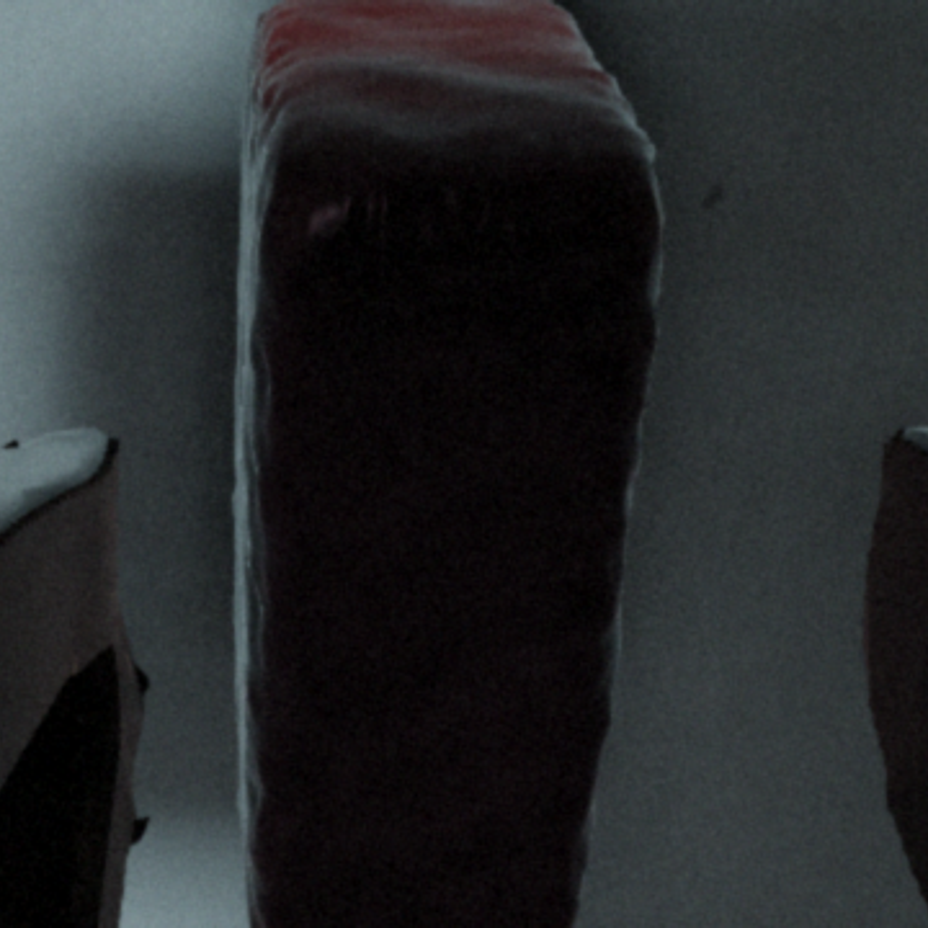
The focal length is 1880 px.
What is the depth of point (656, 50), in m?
0.14
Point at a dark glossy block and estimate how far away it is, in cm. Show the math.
Position in the image: (380, 287)
Endpoints: (235, 460), (639, 469)
Apparent size = √((639 − 235)² + (469 − 460)²) = 404 px
Physical size ≈ 2.5 cm
Depth = focal length × physical size / apparent size = 1880 × 2.5 / 404 = 11.6 cm
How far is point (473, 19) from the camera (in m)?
0.13
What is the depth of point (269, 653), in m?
0.12
